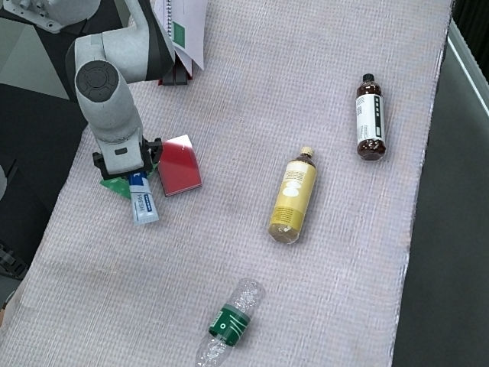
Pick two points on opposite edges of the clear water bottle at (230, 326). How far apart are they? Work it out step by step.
Actual span: about 5.8 cm
Endpoints: (215, 317), (242, 334)
Span in pixels = sqrt((242 - 215)^2 + (334 - 317)^2) = 32 px
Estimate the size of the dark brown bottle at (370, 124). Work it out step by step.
Actual span: about 17.9 cm
Endpoints: (369, 79), (371, 161)
Span in pixels = sqrt((371 - 369)^2 + (161 - 79)^2) = 82 px
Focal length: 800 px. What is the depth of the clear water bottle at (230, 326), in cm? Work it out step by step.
Depth = focal length * actual span / span in pixels = 800 * 5.8 / 32 = 145.0 cm
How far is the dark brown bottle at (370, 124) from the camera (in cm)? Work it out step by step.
Depth = focal length * actual span / span in pixels = 800 * 17.9 / 82 = 174.6 cm
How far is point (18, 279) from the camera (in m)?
2.18
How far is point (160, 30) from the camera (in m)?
1.36
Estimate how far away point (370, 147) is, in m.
1.62
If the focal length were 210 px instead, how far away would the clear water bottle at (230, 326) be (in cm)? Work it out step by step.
Depth = focal length * actual span / span in pixels = 210 * 5.8 / 32 = 38.1 cm
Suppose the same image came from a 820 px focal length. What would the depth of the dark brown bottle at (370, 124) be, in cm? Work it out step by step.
Depth = focal length * actual span / span in pixels = 820 * 17.9 / 82 = 179.0 cm
